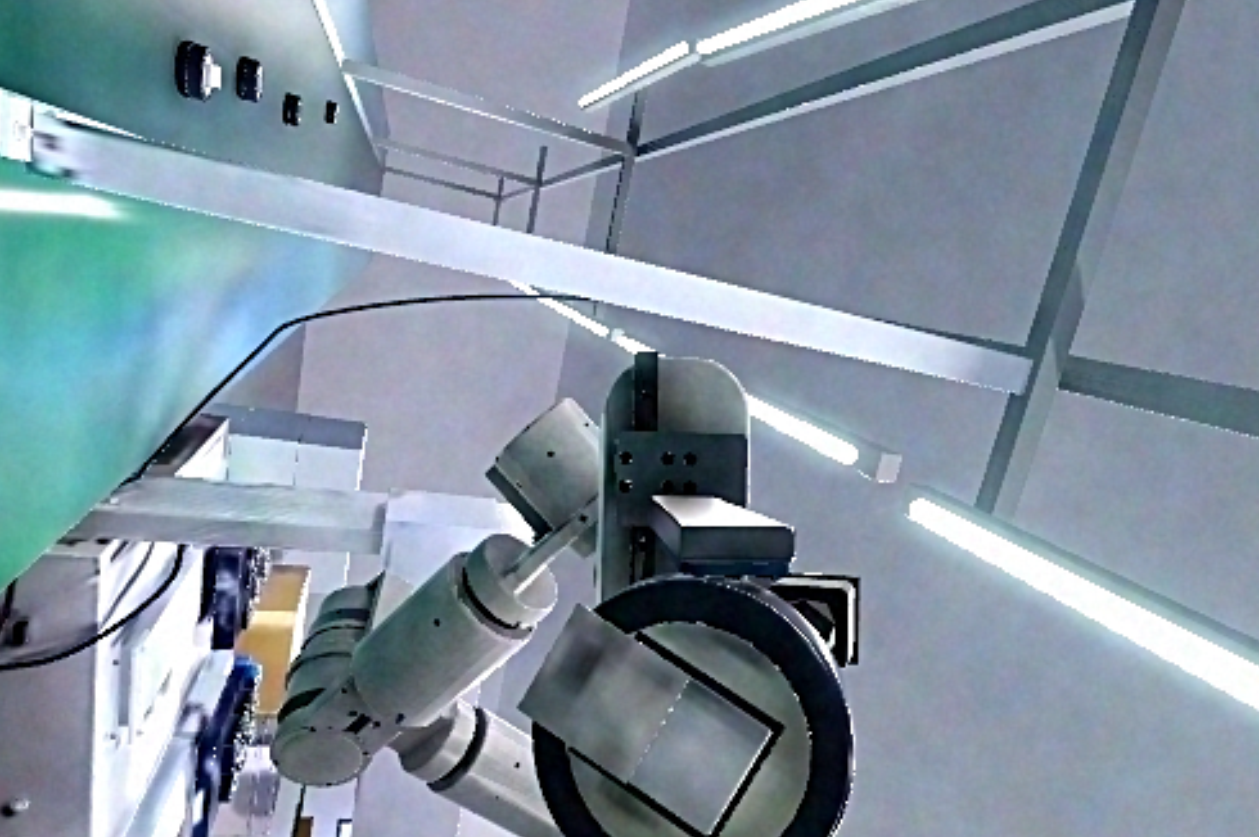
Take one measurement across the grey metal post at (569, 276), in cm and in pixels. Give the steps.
Actual size: about 86.5 cm
Endpoints: (0, 130), (1022, 393)
Size in the image = sqrt((1022 - 0)^2 + (393 - 130)^2) = 1055 px
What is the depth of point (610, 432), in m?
0.227
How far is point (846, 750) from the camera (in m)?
0.117
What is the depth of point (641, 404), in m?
0.224
